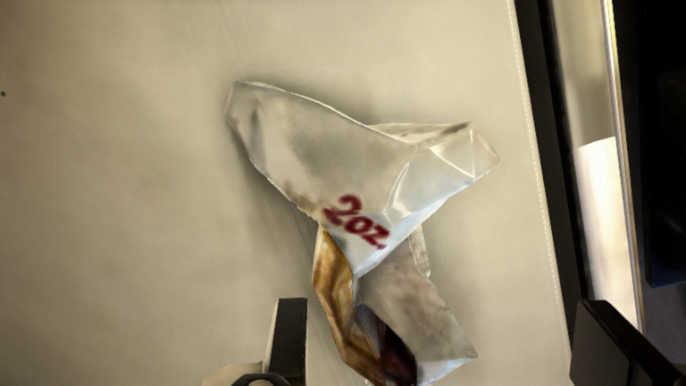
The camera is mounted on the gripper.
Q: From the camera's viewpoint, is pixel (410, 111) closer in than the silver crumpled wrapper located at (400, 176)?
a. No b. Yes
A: a
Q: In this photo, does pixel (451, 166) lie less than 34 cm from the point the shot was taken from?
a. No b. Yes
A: b
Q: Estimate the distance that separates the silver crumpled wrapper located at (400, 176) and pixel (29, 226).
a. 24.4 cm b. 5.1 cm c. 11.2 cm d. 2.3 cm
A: c
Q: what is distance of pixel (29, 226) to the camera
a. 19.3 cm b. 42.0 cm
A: a
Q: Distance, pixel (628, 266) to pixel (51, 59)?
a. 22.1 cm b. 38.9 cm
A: a
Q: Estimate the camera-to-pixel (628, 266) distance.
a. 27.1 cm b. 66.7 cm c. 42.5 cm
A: a
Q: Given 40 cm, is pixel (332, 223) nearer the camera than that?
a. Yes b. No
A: a
